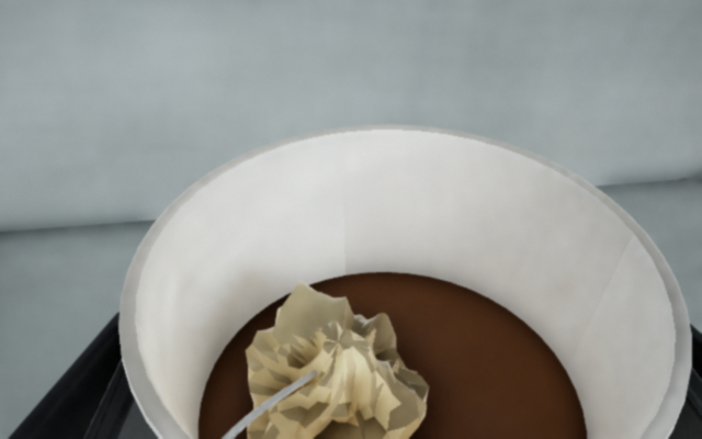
Judging from the image, how far is the point at (666, 274) from the point at (245, 340)? Report lengths in cm. Just the number. Answer: 7.1
Estimate the distance from the camera to the point at (666, 274). Report lengths in cm. Just the number. Answer: 10.1
Given the point at (489, 6) and the point at (644, 266), return the one closer to the camera. Answer: point at (644, 266)
How far away does the point at (615, 363) sit from the point where this was shot? Report lengths in cm. Just the number. Answer: 11.1
In this image, which is closer: the point at (397, 41) or the point at (475, 417)? Answer: point at (475, 417)
